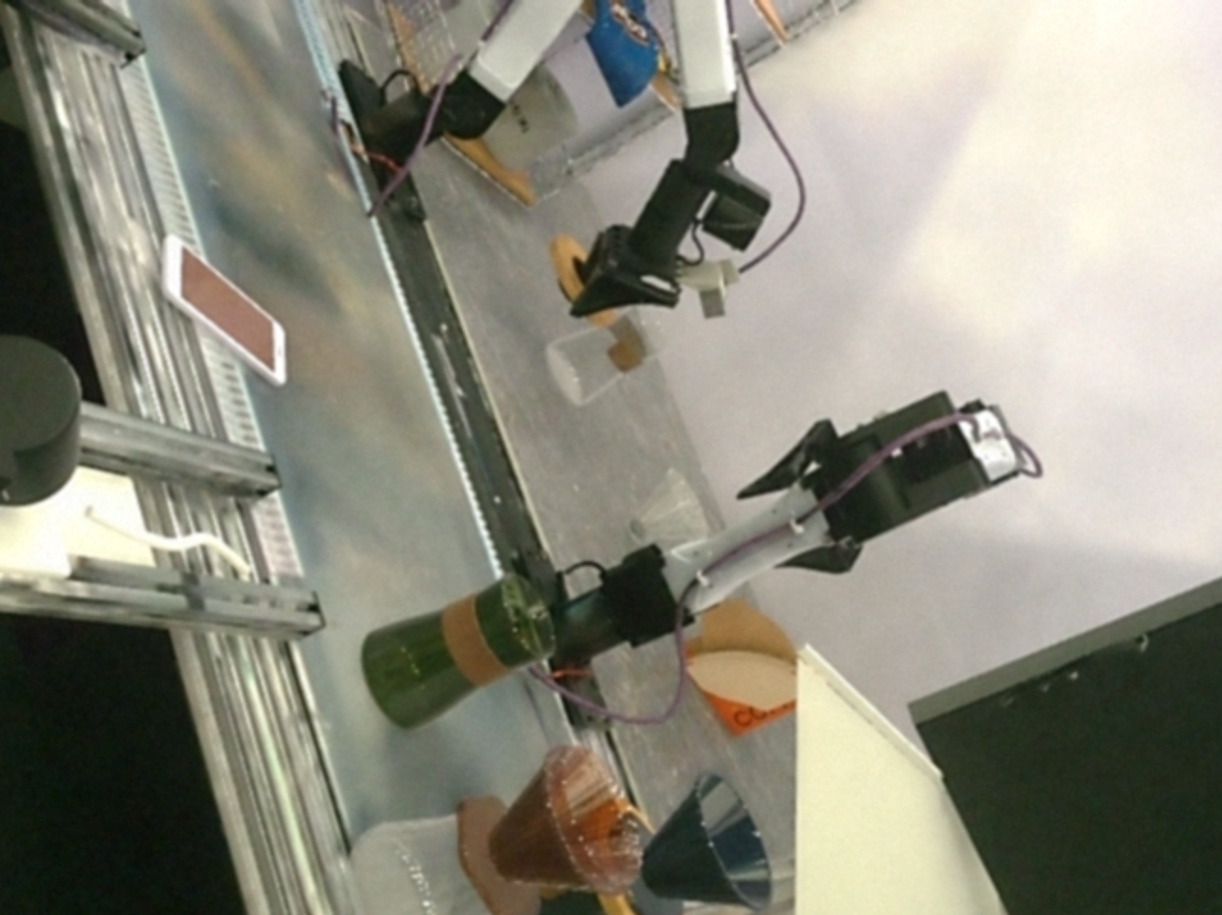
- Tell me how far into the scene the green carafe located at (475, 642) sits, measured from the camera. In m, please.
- Around 1.164 metres
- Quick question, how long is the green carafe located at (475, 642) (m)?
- Around 0.154 metres
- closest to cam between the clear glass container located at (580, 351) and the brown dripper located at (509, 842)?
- The brown dripper
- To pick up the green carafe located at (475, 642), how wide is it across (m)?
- Around 0.070 metres
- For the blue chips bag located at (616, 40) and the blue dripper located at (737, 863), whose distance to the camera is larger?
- The blue chips bag
